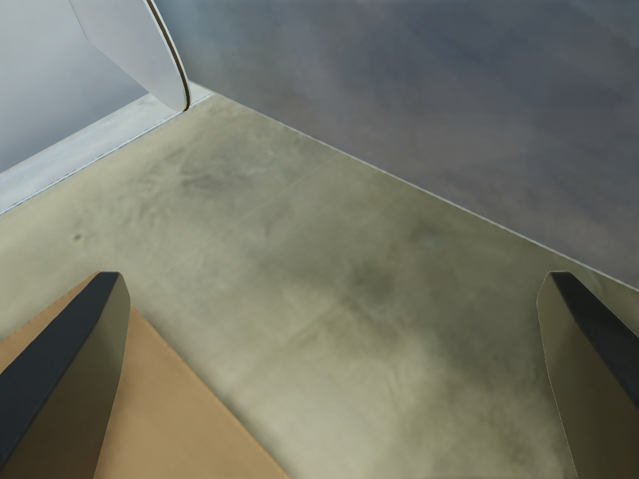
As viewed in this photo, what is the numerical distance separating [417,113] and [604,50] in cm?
3.1

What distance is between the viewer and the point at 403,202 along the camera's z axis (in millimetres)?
188

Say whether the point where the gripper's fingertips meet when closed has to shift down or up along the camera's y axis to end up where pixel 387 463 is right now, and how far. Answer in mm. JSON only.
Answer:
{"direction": "down", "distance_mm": 43}

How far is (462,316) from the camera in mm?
162

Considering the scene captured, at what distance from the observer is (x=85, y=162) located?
23.5 centimetres

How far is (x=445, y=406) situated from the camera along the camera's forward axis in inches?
5.82

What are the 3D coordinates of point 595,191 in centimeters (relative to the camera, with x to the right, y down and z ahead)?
(3.9, -0.7, 8.5)

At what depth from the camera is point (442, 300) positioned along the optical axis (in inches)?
6.52

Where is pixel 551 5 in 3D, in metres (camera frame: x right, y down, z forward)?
(0.027, -0.027, 0.070)

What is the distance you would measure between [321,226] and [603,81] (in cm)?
11.8

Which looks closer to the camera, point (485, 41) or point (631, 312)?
point (485, 41)

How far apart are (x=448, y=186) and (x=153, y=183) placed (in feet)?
0.419

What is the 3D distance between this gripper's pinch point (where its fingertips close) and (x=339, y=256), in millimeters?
55

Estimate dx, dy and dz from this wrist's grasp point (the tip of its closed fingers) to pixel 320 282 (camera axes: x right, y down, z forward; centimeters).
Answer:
(-0.3, 0.3, 5.0)

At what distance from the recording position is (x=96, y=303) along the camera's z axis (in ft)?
0.358

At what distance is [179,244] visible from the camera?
18.6 centimetres

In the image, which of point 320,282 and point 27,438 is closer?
point 27,438

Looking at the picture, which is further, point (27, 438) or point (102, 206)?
point (102, 206)

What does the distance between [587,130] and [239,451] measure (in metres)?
0.101

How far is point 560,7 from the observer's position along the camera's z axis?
0.069 metres

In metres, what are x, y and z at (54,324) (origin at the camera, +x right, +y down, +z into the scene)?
(-0.047, 0.015, 0.105)

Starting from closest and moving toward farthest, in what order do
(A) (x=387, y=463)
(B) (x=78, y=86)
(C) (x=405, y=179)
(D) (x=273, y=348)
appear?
1. (C) (x=405, y=179)
2. (A) (x=387, y=463)
3. (D) (x=273, y=348)
4. (B) (x=78, y=86)

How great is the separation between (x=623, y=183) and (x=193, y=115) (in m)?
0.170

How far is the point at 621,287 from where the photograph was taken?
16.3 cm

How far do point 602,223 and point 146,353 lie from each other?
11.3cm

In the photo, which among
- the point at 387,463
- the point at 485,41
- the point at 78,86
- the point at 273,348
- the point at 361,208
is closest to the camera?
the point at 485,41

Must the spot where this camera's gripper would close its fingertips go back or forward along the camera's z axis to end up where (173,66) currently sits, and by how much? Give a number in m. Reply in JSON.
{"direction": "back", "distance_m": 0.023}
